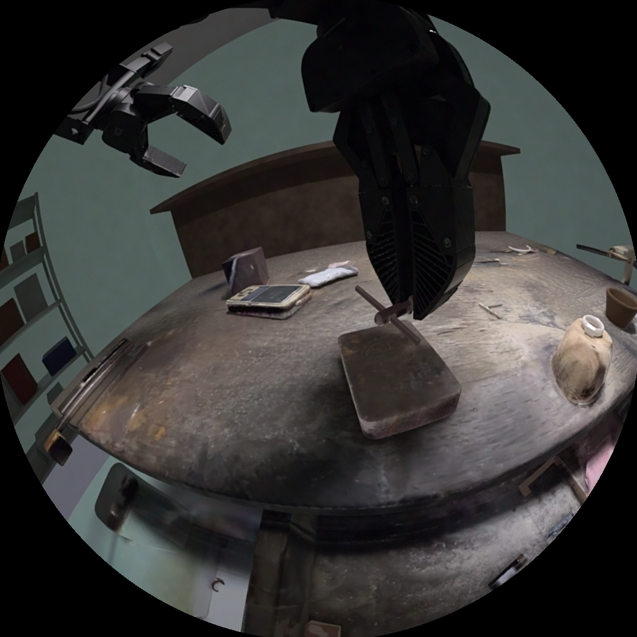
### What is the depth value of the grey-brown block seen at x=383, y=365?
~5.3 inches

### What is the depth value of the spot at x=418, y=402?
~4.0 inches

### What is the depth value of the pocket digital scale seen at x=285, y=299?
~10.6 inches

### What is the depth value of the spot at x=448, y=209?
~2.8 inches

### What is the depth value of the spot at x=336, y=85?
~2.5 inches

